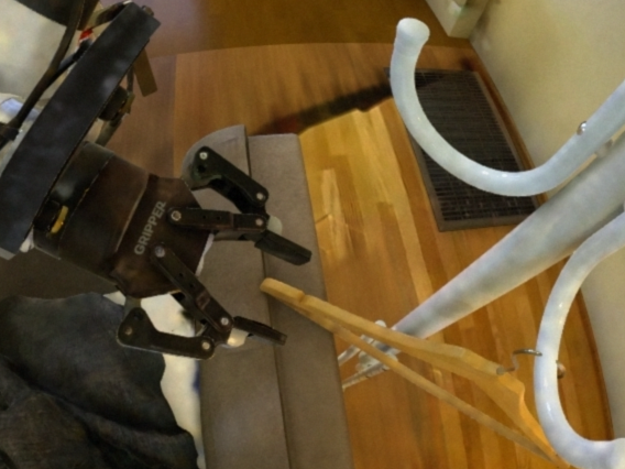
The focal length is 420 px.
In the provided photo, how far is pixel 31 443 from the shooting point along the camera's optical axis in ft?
0.984

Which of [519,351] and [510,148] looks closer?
[519,351]

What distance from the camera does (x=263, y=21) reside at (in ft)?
5.556

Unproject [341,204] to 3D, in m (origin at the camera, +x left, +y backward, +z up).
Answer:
(-0.093, -1.322, 0.097)

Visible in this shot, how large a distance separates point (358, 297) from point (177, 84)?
3.449 feet

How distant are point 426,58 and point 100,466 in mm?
1835

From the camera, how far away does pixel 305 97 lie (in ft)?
4.941

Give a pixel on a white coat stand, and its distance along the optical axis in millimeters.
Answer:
(609, 211), 186 millimeters

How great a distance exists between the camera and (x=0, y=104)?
18.5 cm

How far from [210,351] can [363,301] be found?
0.988 metres

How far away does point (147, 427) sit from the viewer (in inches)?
16.06

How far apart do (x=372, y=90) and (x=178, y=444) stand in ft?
4.768

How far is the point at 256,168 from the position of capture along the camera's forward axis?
1.761 feet

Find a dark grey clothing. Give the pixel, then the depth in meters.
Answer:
(59,453), 0.320 meters

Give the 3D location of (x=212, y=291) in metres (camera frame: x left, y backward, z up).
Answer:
(0.114, -0.464, -0.064)

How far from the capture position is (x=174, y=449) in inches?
15.82

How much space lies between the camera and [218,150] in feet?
1.766

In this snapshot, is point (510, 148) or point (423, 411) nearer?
point (423, 411)

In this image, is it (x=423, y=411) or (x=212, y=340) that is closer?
(x=212, y=340)
